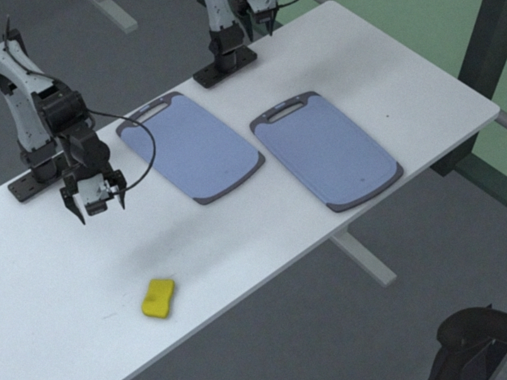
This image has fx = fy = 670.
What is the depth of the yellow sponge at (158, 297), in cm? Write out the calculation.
True span: about 5.7 cm
Edge pixels: (146, 295), (170, 300)
Apparent span = sqrt((170 - 146)^2 + (300 - 295)^2) = 25 px
Depth = focal length * true span / apparent span = 670 * 5.7 / 25 = 152.8 cm
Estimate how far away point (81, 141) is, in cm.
123.3
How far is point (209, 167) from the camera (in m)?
1.753
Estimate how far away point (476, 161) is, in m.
2.672
